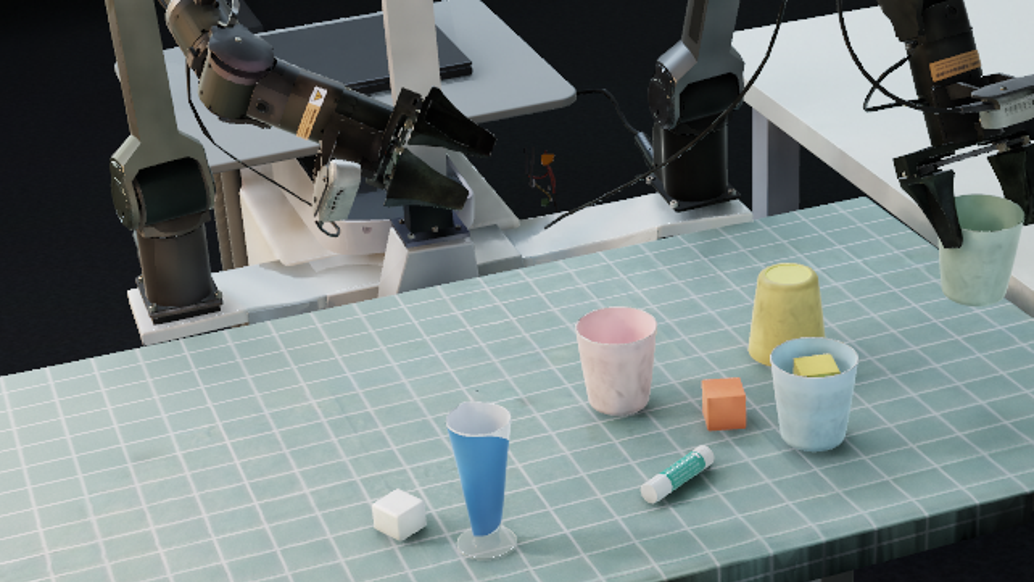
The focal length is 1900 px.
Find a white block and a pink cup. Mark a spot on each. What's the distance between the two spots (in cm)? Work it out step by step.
White block: pixel (406, 515), depth ≈ 161.2 cm
Pink cup: pixel (616, 352), depth ≈ 172.9 cm
Difference in the image plane ≈ 23.5 cm
Depth difference = 172.9 − 161.2 = 11.7 cm
Total distance = √(difference in the image plane² + depth difference²) = √(23.5² + 11.7²) = 26.3 cm
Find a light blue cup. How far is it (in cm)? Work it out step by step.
Pixel: (817, 428)
Edge pixels: (814, 337), (814, 451)
Size in pixels = 451 − 337 = 114 px
Real size ≈ 10.3 cm
Distance from the camera = focal length × real size / size in pixels = 1900 × 10.3 / 114 = 171.7 cm
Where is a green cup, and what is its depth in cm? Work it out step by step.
Pixel: (997, 224)
Edge pixels: (963, 304), (991, 195)
Size in pixels = √((991 − 963)² + (304 − 195)²) = 113 px
Real size ≈ 10.4 cm
Distance from the camera = focal length × real size / size in pixels = 1900 × 10.4 / 113 = 174.9 cm
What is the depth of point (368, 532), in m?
1.638
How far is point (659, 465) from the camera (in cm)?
169.5
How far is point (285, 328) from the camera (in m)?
1.993
